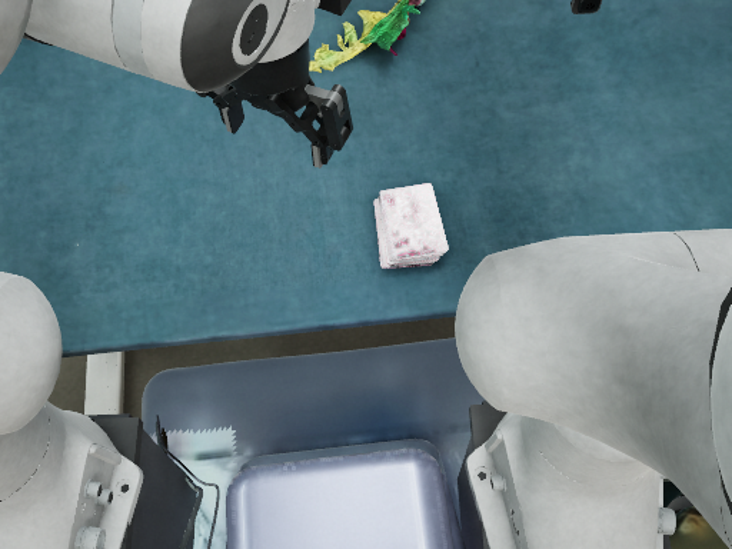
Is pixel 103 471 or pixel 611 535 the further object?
pixel 103 471

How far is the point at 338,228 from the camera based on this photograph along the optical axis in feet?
3.033

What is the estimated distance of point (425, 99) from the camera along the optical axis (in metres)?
1.008

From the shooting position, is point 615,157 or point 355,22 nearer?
point 615,157

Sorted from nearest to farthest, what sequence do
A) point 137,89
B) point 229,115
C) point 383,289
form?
point 229,115 < point 383,289 < point 137,89

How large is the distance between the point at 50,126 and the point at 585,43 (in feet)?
2.228

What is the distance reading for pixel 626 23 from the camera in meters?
1.058

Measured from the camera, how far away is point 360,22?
3.508ft

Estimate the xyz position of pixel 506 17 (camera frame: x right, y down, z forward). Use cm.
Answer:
(18.4, -33.6, 106.7)

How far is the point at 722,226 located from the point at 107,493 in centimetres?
70.6

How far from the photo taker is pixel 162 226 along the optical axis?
3.052 ft

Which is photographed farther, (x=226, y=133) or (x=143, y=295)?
(x=226, y=133)

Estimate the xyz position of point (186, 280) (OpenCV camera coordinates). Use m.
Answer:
(-0.198, 0.007, 0.897)

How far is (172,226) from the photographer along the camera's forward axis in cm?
93.0

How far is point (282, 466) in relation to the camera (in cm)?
77.9

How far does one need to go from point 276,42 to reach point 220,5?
0.133 metres

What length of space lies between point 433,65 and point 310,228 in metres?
0.281

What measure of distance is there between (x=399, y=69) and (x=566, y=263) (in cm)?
64.0

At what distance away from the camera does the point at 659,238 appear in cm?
47.0

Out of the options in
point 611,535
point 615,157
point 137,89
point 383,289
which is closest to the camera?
point 611,535

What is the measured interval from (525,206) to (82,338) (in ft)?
1.674

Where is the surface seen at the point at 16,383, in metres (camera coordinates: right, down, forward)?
(-0.198, 0.062, 0.461)

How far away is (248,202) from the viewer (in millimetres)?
943
